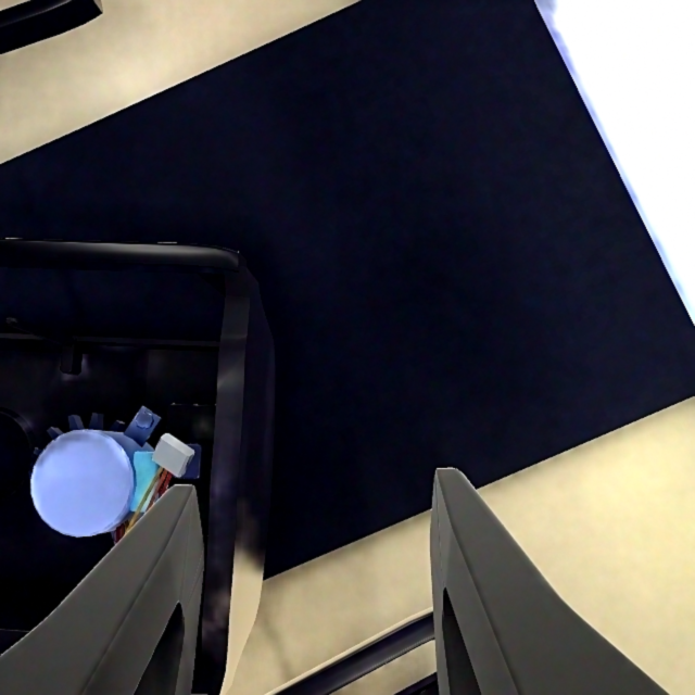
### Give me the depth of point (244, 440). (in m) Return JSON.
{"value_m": 0.205}

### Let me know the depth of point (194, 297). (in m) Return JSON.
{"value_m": 0.277}

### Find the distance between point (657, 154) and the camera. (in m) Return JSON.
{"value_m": 0.272}

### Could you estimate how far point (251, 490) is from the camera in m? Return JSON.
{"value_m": 0.218}

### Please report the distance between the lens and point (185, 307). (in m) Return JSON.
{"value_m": 0.277}

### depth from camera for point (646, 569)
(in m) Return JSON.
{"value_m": 0.255}

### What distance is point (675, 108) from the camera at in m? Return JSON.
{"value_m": 0.276}

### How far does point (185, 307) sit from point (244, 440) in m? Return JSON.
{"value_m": 0.085}

